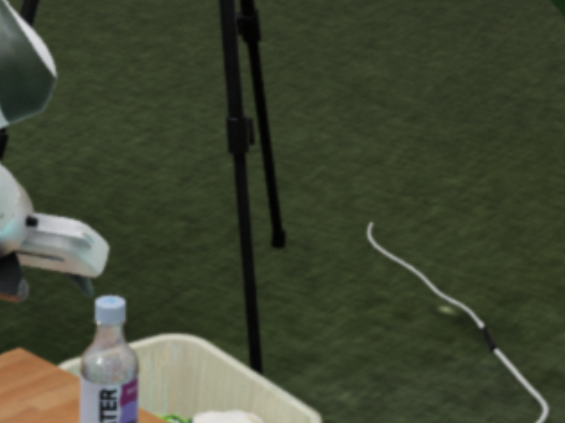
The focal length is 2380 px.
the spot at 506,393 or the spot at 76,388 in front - the spot at 76,388
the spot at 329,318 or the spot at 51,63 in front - the spot at 51,63
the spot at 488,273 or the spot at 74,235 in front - the spot at 74,235
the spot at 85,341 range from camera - 13.0 feet
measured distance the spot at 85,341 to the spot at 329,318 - 1.4 feet
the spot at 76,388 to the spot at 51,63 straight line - 2.0 feet
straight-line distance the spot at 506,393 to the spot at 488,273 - 1.6 feet
